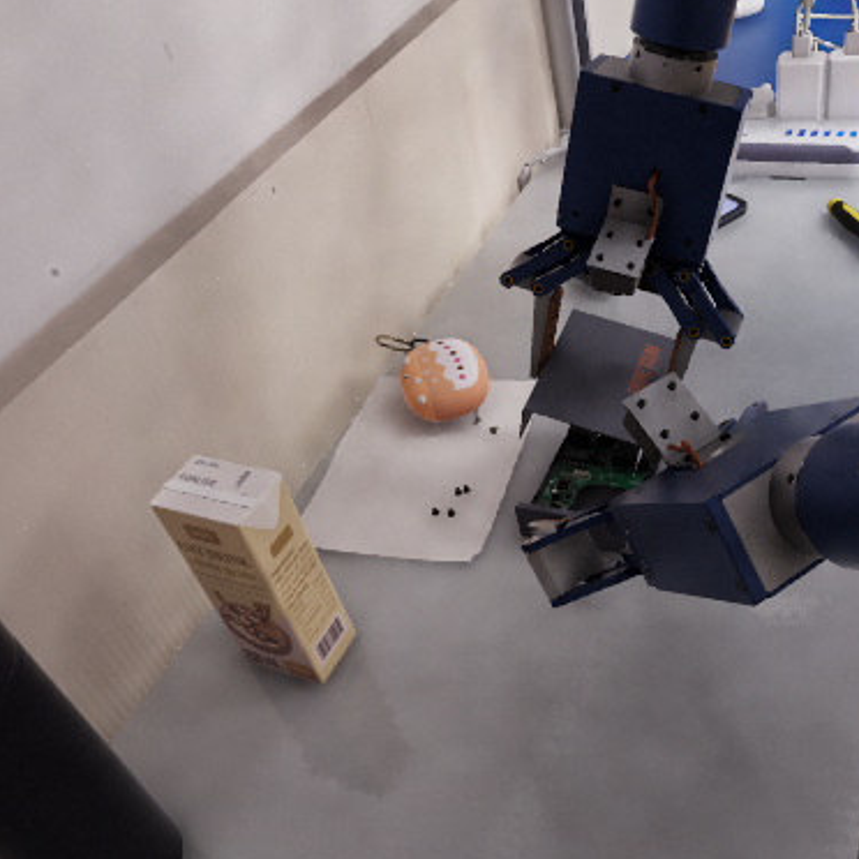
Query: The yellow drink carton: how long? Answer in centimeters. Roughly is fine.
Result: 14 centimetres.
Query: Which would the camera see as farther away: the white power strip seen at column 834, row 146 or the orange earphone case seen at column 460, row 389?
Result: The white power strip.
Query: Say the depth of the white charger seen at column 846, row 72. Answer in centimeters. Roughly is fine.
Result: 84 centimetres.
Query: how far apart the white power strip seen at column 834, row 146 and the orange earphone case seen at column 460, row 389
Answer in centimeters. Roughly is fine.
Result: 41 centimetres.
